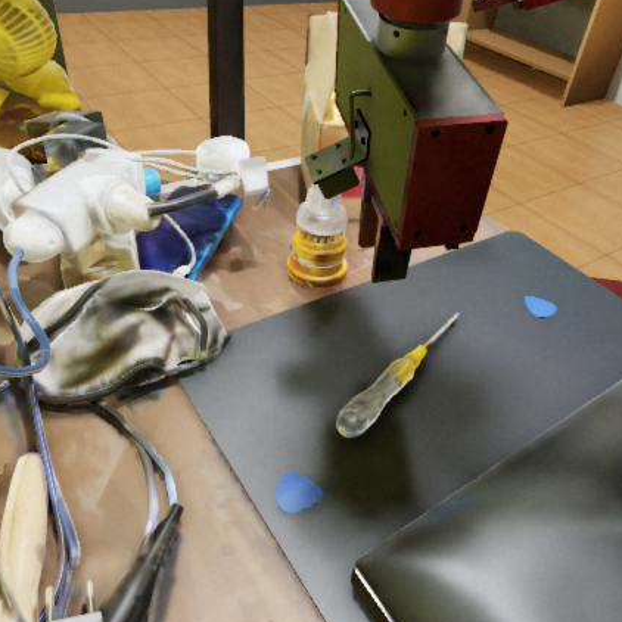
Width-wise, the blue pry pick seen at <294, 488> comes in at 29 mm.
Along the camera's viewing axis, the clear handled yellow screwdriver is 375 mm out.
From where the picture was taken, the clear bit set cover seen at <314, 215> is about 481 mm away.
